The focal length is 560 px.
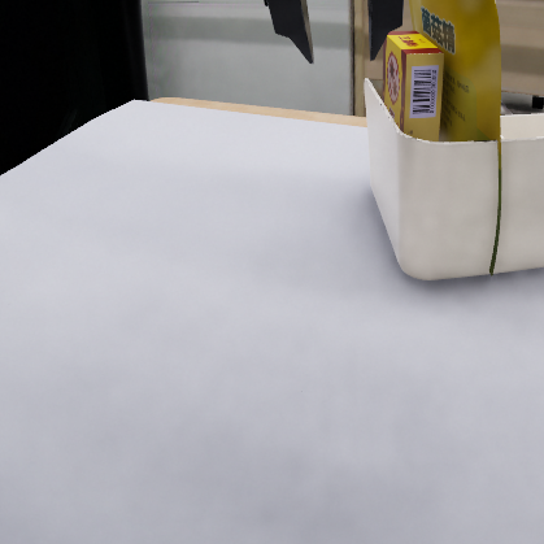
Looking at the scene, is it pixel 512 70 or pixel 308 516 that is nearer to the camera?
pixel 308 516

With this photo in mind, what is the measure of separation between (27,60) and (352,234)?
161.9 cm

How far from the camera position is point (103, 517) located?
20.7cm

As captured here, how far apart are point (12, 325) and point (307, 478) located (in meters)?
0.185

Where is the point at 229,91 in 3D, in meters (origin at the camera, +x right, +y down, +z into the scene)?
(-0.131, -0.556, 1.647)

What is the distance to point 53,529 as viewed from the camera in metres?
0.200

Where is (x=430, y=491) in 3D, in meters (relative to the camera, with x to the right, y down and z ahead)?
(0.065, 0.093, 0.215)

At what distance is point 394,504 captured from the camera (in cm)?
21.1

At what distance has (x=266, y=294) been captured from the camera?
1.059ft

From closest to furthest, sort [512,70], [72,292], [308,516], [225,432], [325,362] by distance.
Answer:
[308,516]
[225,432]
[325,362]
[72,292]
[512,70]

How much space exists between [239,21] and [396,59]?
4.406ft

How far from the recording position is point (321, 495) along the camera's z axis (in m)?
0.217

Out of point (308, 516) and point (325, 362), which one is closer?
point (308, 516)

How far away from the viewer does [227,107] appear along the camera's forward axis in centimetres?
62.4

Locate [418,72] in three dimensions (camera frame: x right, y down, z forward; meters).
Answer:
(0.085, -0.108, 0.290)

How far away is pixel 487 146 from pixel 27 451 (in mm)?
264

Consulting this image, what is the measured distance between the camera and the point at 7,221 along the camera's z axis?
387 millimetres

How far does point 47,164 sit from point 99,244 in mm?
153

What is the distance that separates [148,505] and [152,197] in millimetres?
259

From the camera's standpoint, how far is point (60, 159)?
47.4cm

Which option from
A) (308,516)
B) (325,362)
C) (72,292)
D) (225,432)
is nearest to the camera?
(308,516)

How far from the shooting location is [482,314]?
0.297 meters

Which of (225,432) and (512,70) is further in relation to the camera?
(512,70)
